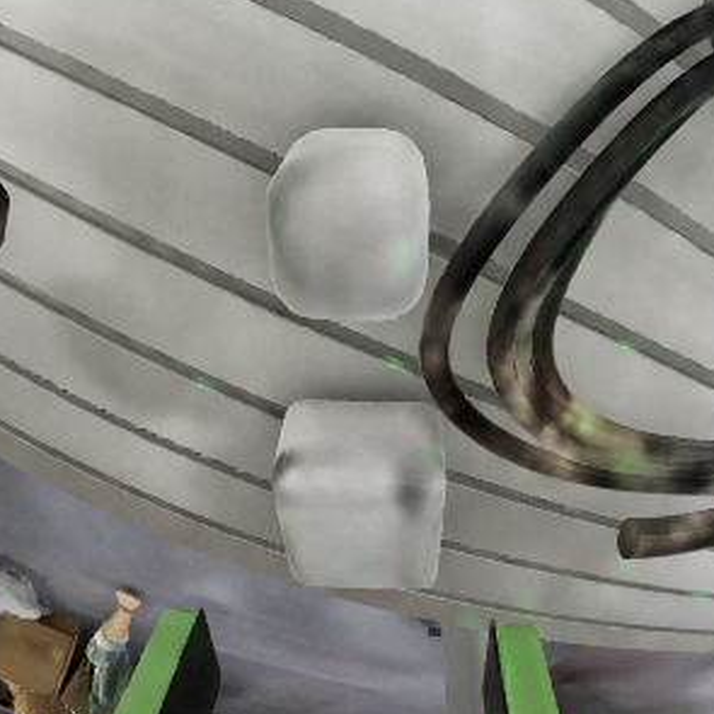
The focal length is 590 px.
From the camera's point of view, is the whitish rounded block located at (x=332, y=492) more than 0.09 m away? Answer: Yes.
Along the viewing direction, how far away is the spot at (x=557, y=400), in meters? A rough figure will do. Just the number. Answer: 0.13
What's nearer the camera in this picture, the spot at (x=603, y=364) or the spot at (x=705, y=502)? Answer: spot at (x=603, y=364)
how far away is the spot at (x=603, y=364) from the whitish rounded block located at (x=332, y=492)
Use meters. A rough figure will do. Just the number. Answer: 0.07
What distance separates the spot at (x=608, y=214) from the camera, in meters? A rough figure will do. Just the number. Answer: 0.11
